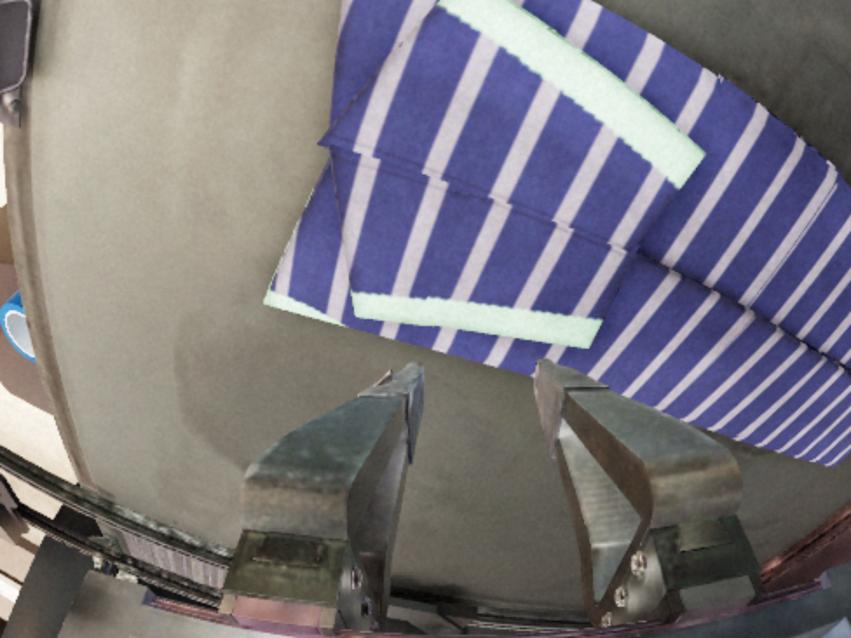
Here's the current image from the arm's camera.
The spot at pixel (496,593), left or right of the fingertips, and how much?
(A) right by 0.03 metres
(B) left by 0.03 metres
A
Give me the depth of the spot at pixel (496,593).
(A) 0.44 metres
(B) 0.74 metres
(C) 1.26 metres
A
I want to know how far the spot at pixel (469,394) is from the camera.
(A) 0.26 metres
(B) 0.42 metres
A
